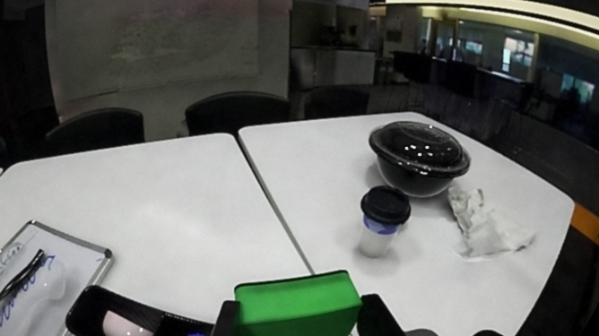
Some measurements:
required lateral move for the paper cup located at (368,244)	right
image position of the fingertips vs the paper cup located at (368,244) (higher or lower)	lower
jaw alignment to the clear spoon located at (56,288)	left 345 mm; down 143 mm
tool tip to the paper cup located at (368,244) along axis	260 mm
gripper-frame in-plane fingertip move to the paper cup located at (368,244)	right 132 mm; down 77 mm
